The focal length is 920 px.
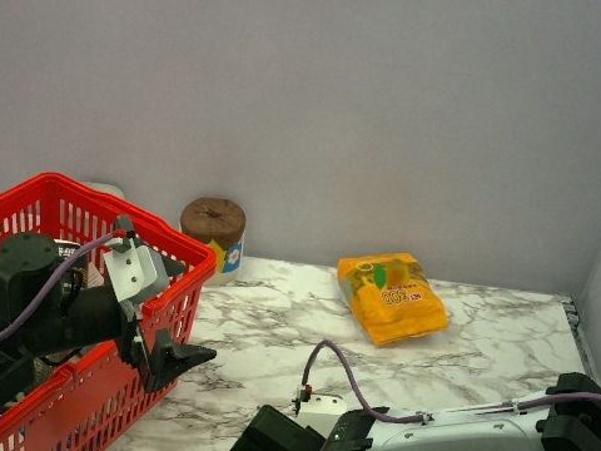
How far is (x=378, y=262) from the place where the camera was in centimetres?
157.9

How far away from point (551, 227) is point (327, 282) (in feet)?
1.334

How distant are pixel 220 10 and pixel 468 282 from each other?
67.3 cm

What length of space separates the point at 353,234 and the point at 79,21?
1.930 feet

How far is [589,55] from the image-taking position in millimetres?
1441

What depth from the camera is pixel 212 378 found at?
1391 mm

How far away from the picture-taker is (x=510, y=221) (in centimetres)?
161.9

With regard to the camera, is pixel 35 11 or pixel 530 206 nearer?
pixel 35 11

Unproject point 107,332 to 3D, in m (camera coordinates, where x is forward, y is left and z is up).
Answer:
(0.913, 0.192, -0.106)

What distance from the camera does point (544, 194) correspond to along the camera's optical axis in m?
1.587

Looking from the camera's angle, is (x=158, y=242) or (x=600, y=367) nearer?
(x=158, y=242)

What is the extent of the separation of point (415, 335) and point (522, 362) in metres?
0.186

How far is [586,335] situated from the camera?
65.39 inches

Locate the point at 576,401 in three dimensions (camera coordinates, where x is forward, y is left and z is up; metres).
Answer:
(0.820, -0.245, -0.156)

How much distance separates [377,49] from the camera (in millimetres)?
1445

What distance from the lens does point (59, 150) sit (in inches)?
61.27
